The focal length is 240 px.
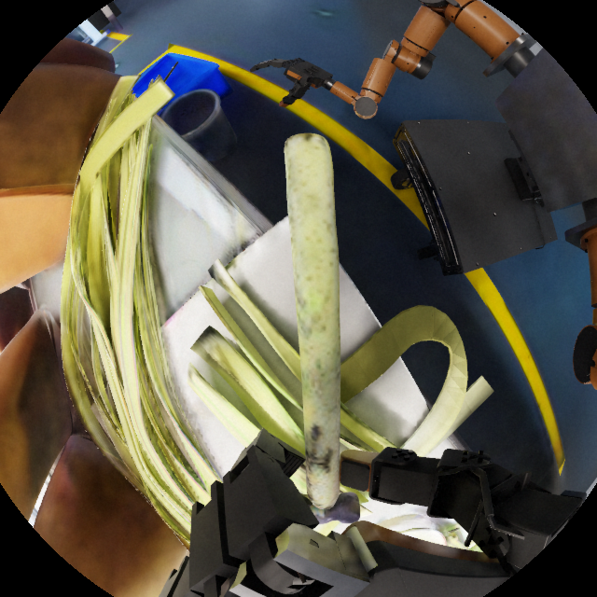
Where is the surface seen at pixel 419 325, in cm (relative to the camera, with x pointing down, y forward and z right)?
(2.2, 18.0, 9.8)

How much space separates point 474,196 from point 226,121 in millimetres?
1049

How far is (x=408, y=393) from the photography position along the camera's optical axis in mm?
186

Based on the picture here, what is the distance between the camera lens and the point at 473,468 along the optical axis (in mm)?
79

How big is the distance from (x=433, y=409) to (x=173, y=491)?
0.949ft

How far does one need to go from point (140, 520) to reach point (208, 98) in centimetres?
135.4

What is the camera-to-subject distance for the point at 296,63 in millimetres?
534

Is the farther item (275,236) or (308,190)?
(275,236)

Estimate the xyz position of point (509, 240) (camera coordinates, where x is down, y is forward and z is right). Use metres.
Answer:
(-0.197, 0.581, 0.715)

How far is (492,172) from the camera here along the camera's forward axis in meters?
0.576

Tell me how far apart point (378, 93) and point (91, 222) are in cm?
88.5

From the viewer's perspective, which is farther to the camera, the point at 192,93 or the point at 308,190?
the point at 192,93

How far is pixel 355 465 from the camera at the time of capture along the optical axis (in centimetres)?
12.9

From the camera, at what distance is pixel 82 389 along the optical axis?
0.221m

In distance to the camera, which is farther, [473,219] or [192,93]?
[192,93]

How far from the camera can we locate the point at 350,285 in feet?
0.613

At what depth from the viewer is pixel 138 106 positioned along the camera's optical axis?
0.505 feet
